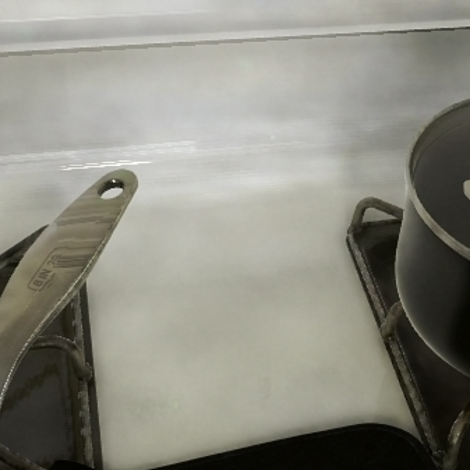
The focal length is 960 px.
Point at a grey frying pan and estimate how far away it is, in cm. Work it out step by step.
Pixel: (91, 232)
Endpoints: (17, 266), (69, 300)
Span in pixels = sqrt((69 - 17)^2 + (300 - 266)^2) = 62 px
True span: about 2.9 cm
Depth = focal length * true span / span in pixels = 960 * 2.9 / 62 = 44.9 cm
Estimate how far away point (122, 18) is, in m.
0.541
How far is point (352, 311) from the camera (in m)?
0.593
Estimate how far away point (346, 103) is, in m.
0.667
